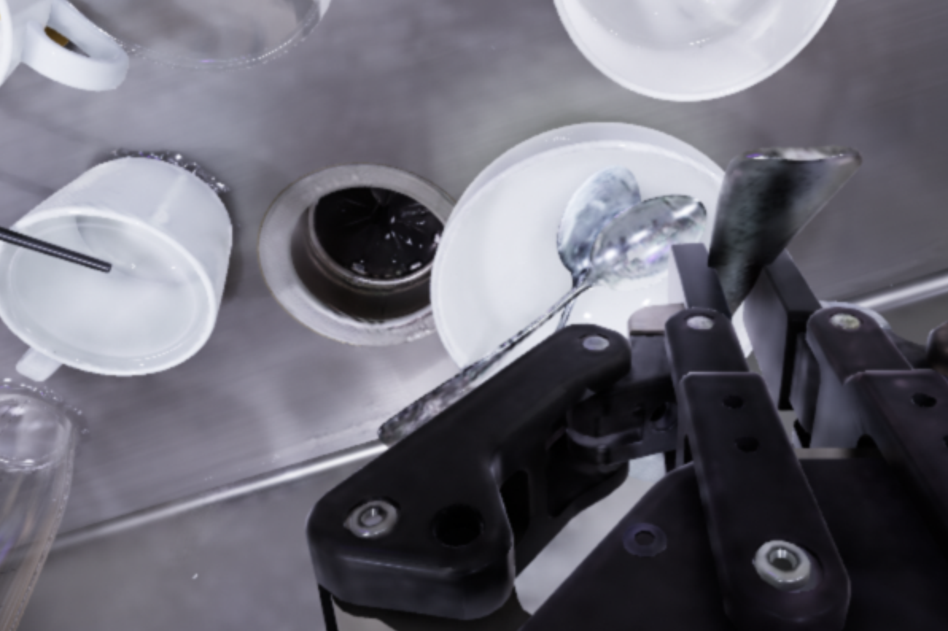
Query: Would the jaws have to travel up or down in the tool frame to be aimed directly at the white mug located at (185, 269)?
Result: down
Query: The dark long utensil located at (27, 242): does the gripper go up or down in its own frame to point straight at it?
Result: down
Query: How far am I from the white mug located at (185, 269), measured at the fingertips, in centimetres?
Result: 26 cm
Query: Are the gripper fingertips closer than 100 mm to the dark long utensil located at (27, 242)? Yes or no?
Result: no
